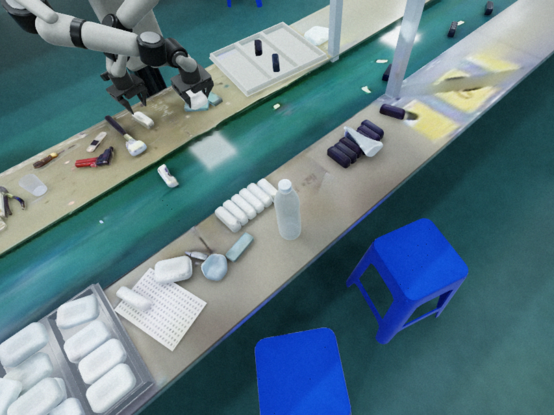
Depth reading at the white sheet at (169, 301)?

83 cm

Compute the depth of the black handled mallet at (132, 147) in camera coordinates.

109 cm

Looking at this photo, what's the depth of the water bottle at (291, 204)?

74 cm

